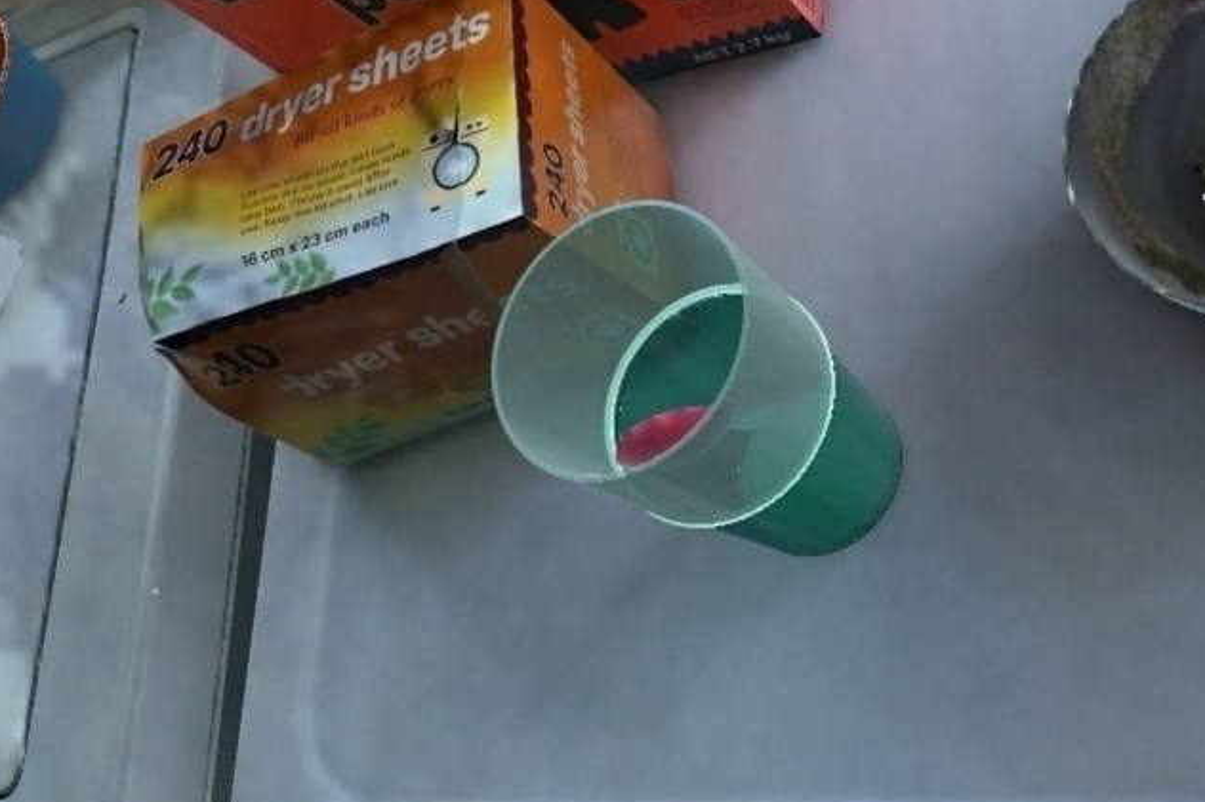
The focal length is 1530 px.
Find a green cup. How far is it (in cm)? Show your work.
Position in the image: (820, 473)
Opposite edges: (608, 495), (792, 299)
Span in pixels = sqrt((792 - 608)^2 + (495 - 299)^2) = 269 px
True span: about 8.0 cm
Distance = focal length * true span / span in pixels = 1530 * 8.0 / 269 = 45.5 cm
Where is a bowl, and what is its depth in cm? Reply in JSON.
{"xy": [1202, 73], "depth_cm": 49.0}
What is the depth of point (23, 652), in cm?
76.4
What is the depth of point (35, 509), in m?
0.796
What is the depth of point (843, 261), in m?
0.569
